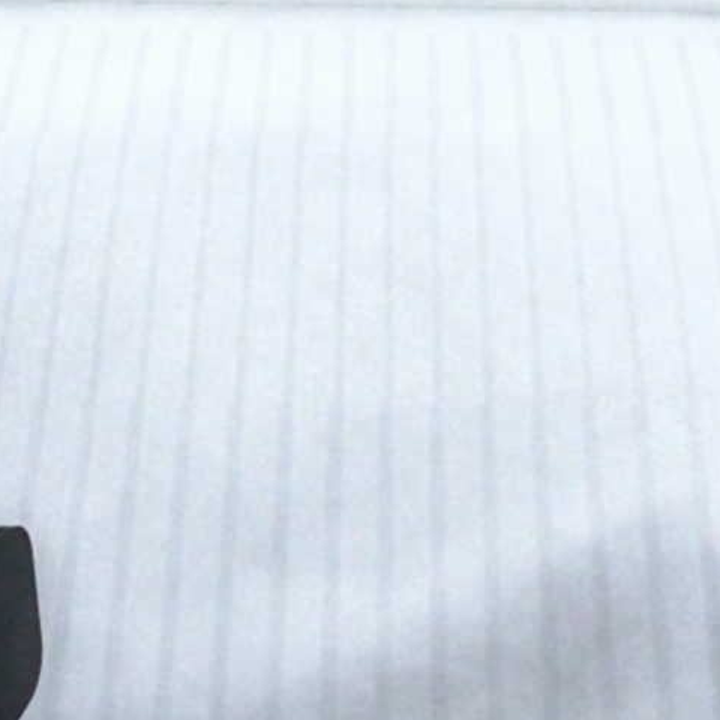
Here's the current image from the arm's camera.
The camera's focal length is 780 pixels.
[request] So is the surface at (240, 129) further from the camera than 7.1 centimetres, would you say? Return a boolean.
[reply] true
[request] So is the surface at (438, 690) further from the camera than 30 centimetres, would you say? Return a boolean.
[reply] false
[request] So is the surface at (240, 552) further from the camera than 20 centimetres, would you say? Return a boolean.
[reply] false
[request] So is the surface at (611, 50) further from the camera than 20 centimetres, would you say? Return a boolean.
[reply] false
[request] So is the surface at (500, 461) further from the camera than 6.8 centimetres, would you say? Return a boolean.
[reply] true
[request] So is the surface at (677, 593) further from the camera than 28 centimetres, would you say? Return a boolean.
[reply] false
